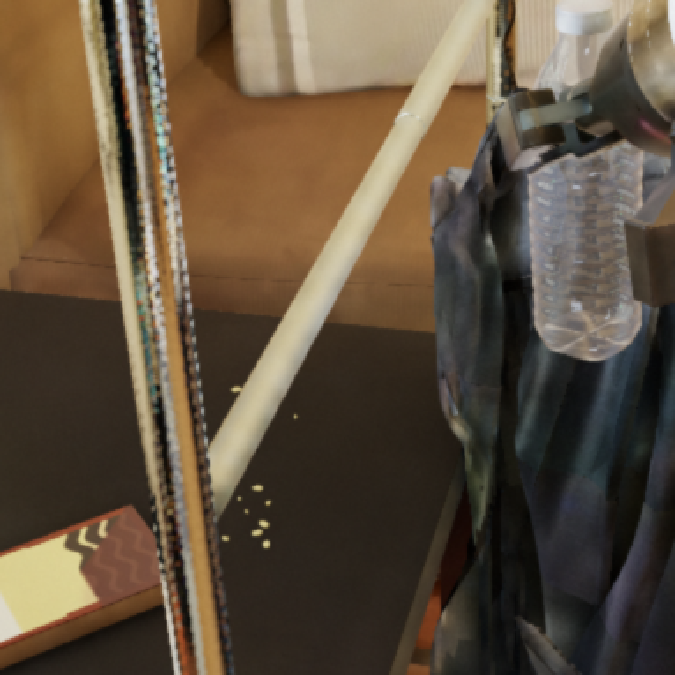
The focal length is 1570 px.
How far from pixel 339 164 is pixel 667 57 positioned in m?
1.206

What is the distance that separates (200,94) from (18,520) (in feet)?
2.851

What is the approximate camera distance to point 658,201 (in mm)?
657

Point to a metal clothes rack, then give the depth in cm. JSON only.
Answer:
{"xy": [177, 492], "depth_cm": 61.0}

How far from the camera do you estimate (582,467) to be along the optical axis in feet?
3.800

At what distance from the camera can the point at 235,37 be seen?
2008 mm

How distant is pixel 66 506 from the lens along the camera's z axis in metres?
1.310

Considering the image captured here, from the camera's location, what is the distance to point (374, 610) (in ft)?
3.894

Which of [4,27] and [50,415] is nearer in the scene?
[50,415]

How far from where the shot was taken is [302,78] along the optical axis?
78.55 inches

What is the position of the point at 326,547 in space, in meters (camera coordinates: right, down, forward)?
(-0.008, 0.165, 1.250)

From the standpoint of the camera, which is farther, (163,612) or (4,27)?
(4,27)

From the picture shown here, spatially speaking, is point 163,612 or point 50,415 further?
point 50,415

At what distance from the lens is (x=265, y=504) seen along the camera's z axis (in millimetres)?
1299

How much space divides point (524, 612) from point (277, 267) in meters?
0.456

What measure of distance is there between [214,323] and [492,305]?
39.1cm

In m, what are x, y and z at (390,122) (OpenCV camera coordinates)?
(0.065, -0.262, 1.909)

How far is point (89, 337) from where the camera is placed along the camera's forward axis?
1.529 meters
